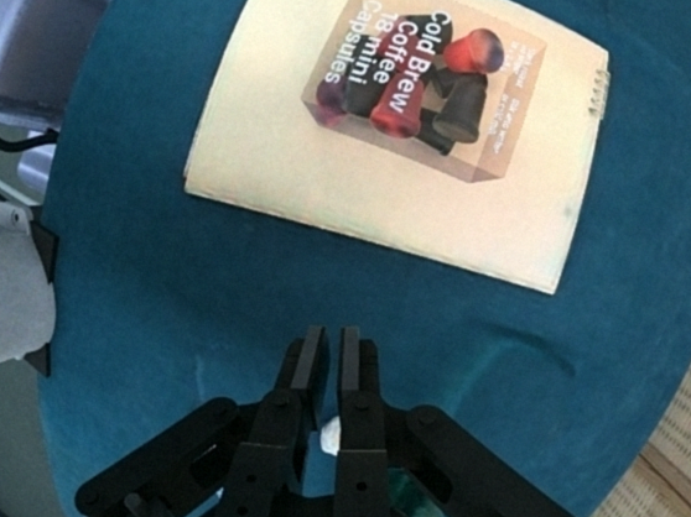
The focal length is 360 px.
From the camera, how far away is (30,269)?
9.97 inches

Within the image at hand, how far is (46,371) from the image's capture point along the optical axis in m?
0.290

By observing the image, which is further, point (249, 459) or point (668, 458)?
point (668, 458)

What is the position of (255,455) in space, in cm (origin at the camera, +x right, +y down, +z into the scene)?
(-2.3, 4.8, 7.6)

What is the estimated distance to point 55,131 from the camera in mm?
386

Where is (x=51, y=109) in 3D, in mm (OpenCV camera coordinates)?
(-423, -208, 353)

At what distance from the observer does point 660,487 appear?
36.0cm

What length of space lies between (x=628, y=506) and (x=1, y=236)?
1.037m

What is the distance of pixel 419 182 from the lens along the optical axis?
0.236 m

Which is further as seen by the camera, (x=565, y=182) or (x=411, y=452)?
(x=565, y=182)

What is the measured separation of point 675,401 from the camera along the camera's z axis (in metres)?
0.420

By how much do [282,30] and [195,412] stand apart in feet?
0.821

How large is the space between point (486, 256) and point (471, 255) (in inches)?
0.45

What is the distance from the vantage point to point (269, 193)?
24.3 cm

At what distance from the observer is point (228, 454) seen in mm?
96

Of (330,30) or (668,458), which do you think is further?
(668,458)

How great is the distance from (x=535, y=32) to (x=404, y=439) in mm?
288

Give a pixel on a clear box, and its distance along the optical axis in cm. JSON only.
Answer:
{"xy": [419, 109], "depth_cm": 16.5}
